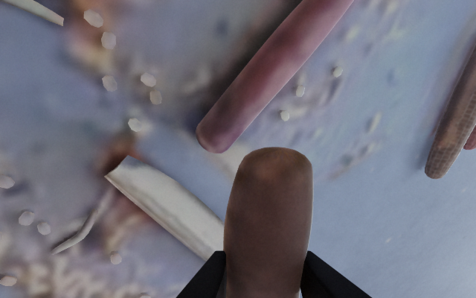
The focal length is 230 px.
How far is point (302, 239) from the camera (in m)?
0.07
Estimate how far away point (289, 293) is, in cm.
7.4
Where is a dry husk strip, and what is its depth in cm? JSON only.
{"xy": [134, 176], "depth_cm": 14.7}
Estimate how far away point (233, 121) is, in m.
0.14
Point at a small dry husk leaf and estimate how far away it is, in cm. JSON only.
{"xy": [36, 10], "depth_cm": 11.2}
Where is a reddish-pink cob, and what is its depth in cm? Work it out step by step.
Pixel: (310, 22)
Edge pixels: (255, 54), (287, 81)
Size in the image = sqrt((287 - 255)**2 + (81 - 54)**2) = 42 px
True size ~ 2.8 cm
Distance from the camera = focal length * true size / size in the image = 230 * 2.8 / 42 = 15.3 cm
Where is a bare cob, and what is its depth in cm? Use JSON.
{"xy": [282, 195], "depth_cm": 6.0}
